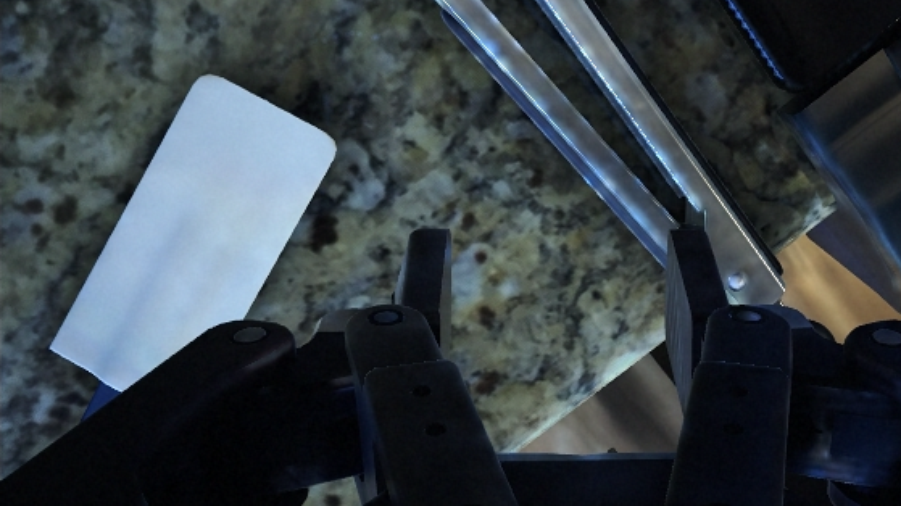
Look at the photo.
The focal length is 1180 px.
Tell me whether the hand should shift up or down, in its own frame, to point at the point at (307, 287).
For pointing at the point at (307, 287), the required vertical shift in the end effector's frame is down.
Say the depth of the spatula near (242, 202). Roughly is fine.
Depth: 32 cm.
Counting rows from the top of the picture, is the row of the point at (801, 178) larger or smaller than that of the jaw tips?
The row number is smaller for the point at (801, 178).
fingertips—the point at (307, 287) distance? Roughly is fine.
It measures 14 cm.
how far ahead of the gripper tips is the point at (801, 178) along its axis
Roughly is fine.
Still 14 cm.
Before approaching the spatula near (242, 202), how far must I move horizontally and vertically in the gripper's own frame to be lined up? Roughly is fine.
Shift 8 cm to the left and 2 cm down.
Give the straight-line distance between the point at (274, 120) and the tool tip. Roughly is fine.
I estimate 13 cm.
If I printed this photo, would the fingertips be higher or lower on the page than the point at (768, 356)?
The fingertips are higher in the photo.
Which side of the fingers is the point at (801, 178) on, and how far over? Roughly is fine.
Approximately 8 cm to the right.
